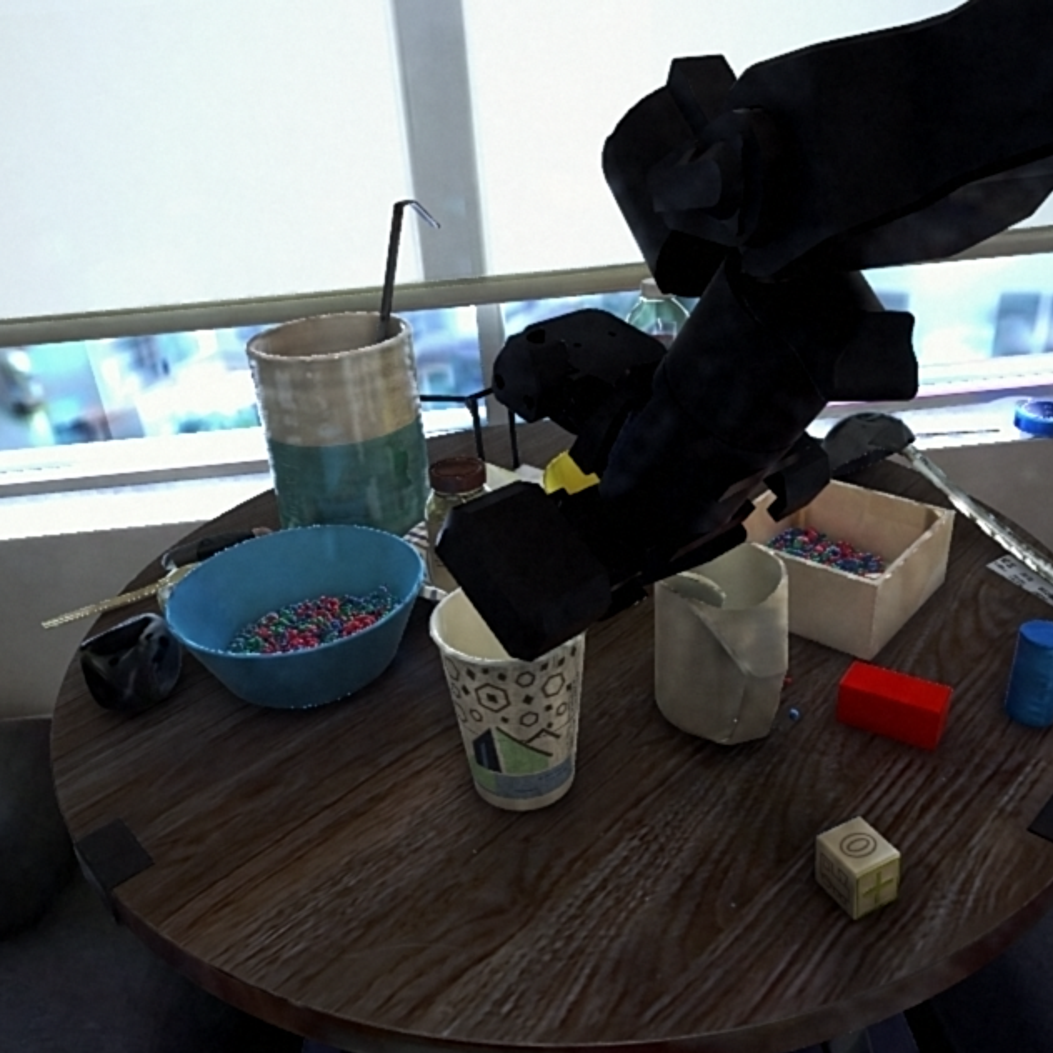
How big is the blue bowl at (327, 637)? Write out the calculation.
Real size ≈ 16.4 cm
Edge pixels: (165, 616), (408, 616)
Size in pixels = 408 - 165 = 243 px
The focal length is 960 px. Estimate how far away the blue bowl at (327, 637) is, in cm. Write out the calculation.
Depth = focal length * real size / size in pixels = 960 * 16.4 / 243 = 64.8 cm
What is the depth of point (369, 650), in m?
0.627
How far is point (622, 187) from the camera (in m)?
0.357
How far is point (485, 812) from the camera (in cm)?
55.3
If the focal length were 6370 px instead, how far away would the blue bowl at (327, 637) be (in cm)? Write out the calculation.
Depth = focal length * real size / size in pixels = 6370 * 16.4 / 243 = 429.9 cm
